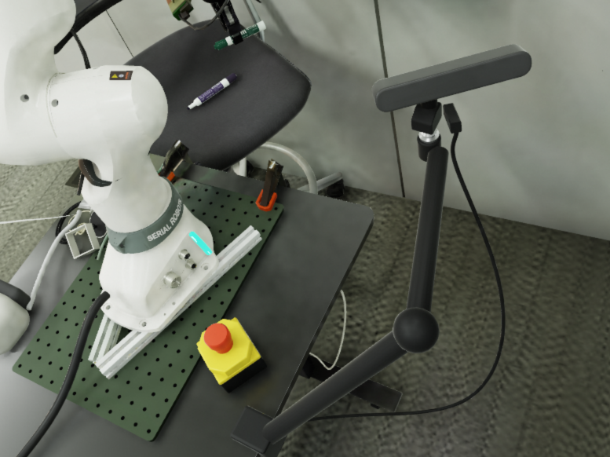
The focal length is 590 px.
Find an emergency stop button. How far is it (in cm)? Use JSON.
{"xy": [240, 359], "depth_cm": 85.7}
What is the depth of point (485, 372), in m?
1.653
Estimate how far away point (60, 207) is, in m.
2.427
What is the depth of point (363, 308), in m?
1.852
